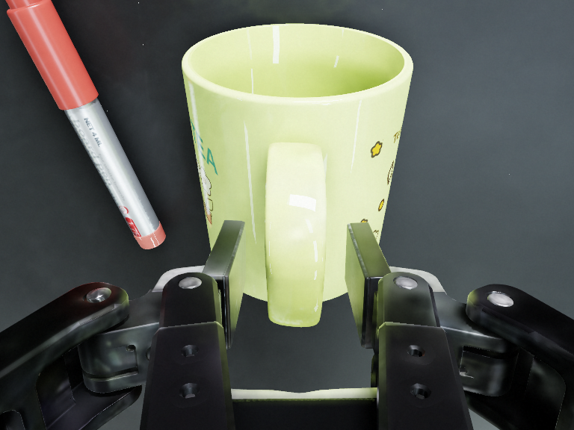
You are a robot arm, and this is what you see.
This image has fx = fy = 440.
Which is the far one, the marker seen at <117, 184> or point <268, 39>?
=> The marker seen at <117, 184>.
Which is the far one, point <328, 253> or point <525, 233>?
=> Point <525, 233>.
Which is the far one, point <469, 56> or point <237, 132>?
=> Point <469, 56>.
